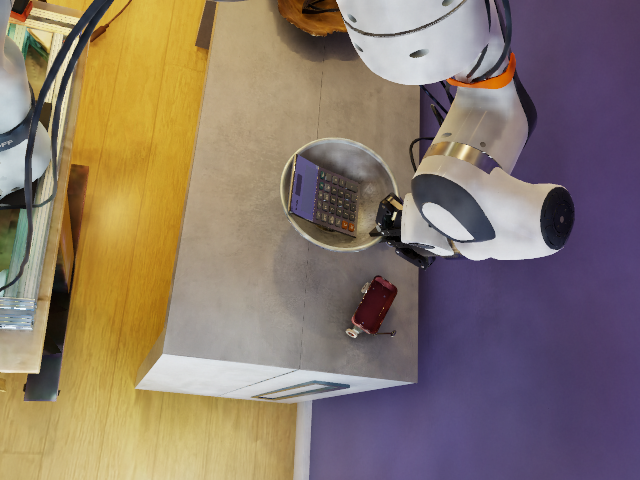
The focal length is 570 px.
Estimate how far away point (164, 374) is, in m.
1.153
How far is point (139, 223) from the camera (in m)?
1.683
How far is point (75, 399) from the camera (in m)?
1.485
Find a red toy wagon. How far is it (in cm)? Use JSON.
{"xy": [384, 291], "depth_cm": 101.1}
